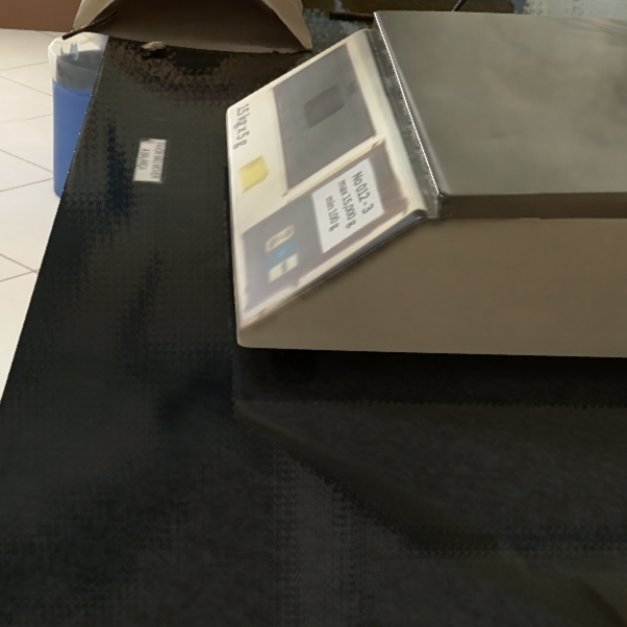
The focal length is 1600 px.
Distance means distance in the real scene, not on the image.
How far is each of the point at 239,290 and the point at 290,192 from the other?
0.312 feet

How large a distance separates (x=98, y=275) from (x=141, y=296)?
34 millimetres

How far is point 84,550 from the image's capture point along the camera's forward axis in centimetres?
60.1

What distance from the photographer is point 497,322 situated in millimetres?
748

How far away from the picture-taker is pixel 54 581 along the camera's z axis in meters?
0.581

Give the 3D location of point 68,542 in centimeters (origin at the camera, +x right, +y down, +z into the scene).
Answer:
(-9.3, 8.6, 60.6)

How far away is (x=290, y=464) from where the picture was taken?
26.49 inches

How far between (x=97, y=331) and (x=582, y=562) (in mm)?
279

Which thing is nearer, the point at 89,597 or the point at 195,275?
the point at 89,597

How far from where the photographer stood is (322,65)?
1.016 meters

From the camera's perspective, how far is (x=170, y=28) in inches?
52.60

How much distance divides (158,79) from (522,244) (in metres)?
0.530

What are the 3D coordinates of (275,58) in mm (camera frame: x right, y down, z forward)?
(-30, -203, 1277)

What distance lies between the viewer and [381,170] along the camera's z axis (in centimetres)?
80.0

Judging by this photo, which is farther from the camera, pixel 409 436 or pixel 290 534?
pixel 409 436

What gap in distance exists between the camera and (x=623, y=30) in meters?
1.020

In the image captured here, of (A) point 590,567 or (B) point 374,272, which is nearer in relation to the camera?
(A) point 590,567

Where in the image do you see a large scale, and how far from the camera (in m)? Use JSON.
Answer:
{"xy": [323, 140], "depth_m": 0.894}

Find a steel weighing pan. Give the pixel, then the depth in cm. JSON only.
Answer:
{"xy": [596, 108], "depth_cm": 85.4}
